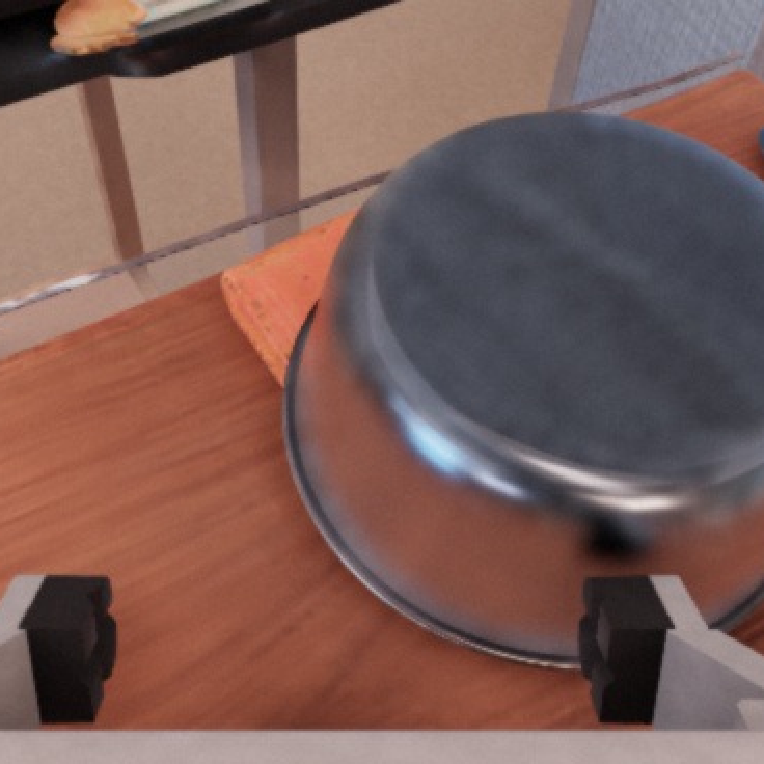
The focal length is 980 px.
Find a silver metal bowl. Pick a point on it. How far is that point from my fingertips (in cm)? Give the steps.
Where the fingertips would meet: at (347, 605), depth ≈ 16.5 cm
Silver metal bowl: at (549, 353), depth ≈ 16.9 cm
Ahead = object depth - fingertip depth = 16.9 - 16.5 = 0.4 cm
Right of the fingertips ≈ 3.5 cm
Down from the fingertips ≈ -4.3 cm
Total distance = √(ahead² + right² + down²) = √(0.4² + 3.5² + (-4.3)²) = 5.6 cm
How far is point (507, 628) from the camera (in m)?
0.186
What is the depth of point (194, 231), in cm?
128.0
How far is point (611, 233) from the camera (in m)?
0.184
